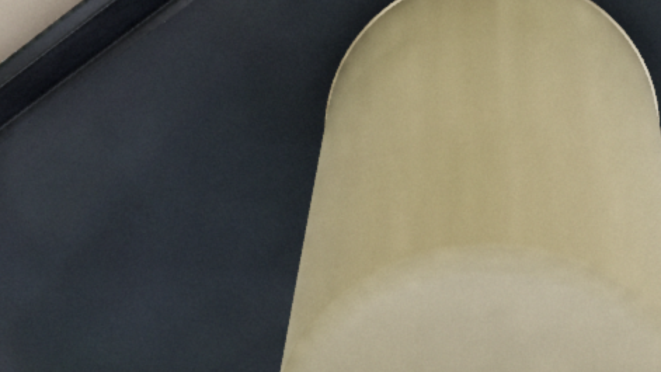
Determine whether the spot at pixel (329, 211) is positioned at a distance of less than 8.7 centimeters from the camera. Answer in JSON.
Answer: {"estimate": false}
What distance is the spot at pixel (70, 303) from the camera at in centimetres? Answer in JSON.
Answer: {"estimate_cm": 36.0}
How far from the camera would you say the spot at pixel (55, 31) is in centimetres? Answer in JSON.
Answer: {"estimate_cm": 31.6}
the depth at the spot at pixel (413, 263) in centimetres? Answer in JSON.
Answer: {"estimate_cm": 17.0}
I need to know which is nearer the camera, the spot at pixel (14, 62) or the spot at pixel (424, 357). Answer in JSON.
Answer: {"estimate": "spot at pixel (424, 357)"}
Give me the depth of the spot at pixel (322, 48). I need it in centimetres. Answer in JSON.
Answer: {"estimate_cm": 32.3}
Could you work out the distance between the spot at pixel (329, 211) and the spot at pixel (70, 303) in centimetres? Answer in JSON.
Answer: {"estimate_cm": 16.7}
